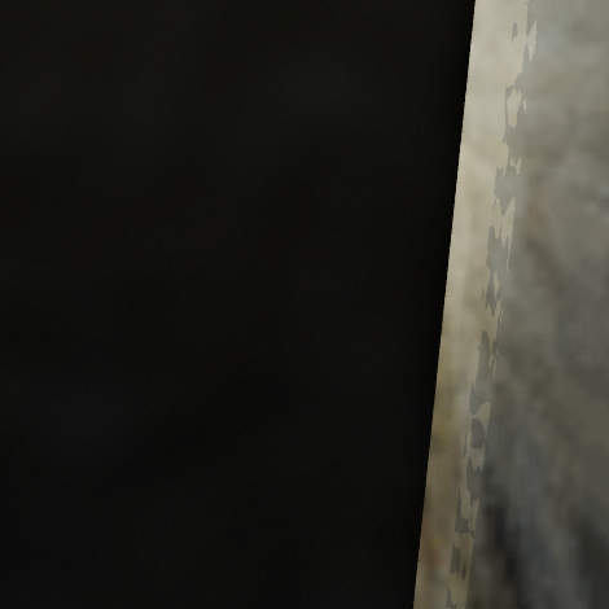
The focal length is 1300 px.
Of the spot at (385, 413) and the spot at (499, 62), which is a longer way from the camera?
Answer: spot at (385, 413)
the spot at (349, 210) further than 3.7 meters from cam
Return a boolean.
Answer: false
What's the camera's distance to the spot at (495, 515) (m)? Leave out the unit.
Answer: 1.53
Camera distance of the spot at (451, 4) (m)? Leave out the unit.
Answer: 1.50
